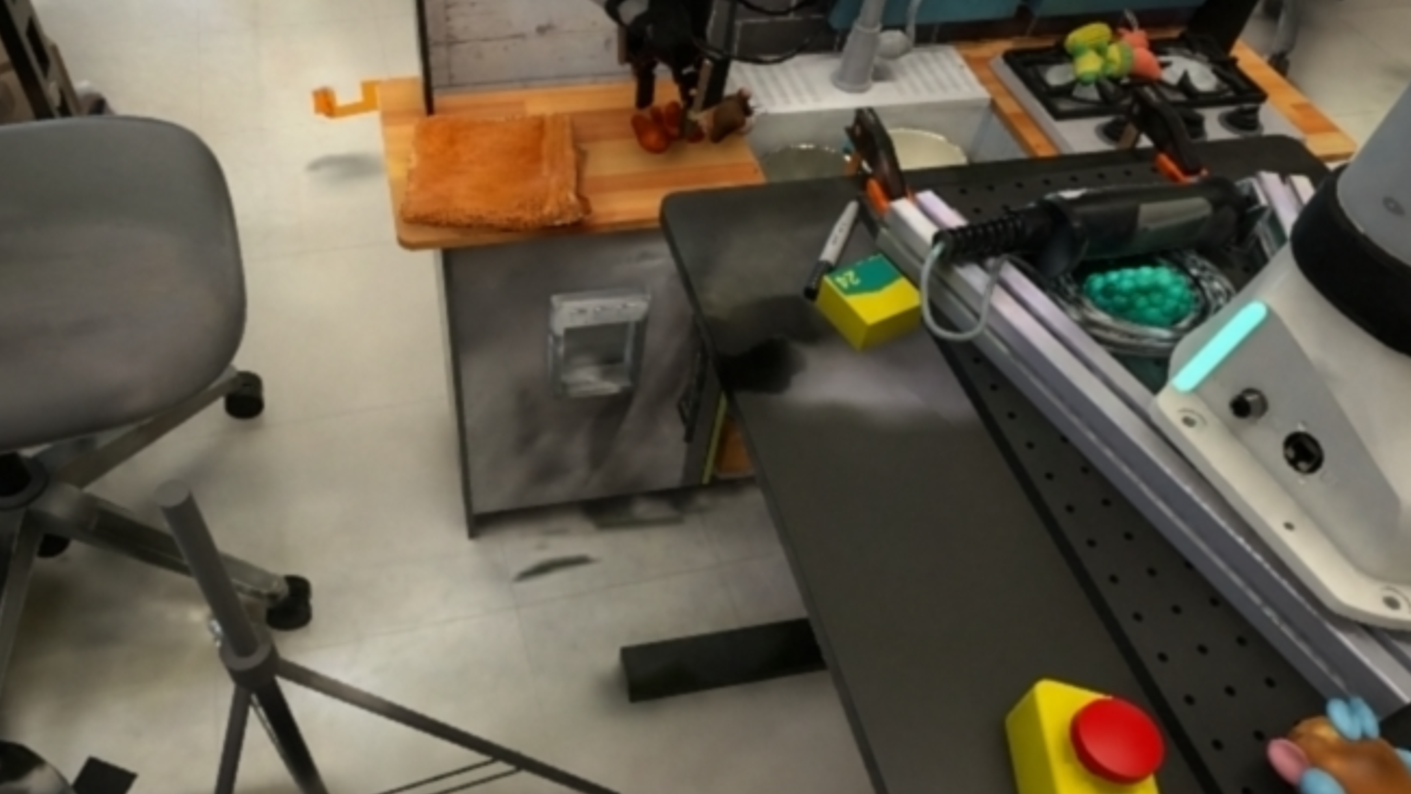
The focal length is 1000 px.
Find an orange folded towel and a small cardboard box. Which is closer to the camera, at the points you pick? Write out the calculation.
Orange folded towel: pixel (499, 194), depth ≈ 101.2 cm
Small cardboard box: pixel (889, 311), depth ≈ 70.0 cm
Comparison: 70.0 < 101.2
Answer: small cardboard box
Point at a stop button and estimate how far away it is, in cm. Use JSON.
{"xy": [1073, 749], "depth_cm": 48.5}
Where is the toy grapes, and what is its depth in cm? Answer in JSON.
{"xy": [1138, 304], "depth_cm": 69.5}
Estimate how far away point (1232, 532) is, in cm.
56.2
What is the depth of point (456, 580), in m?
1.402
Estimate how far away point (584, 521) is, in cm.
147.4
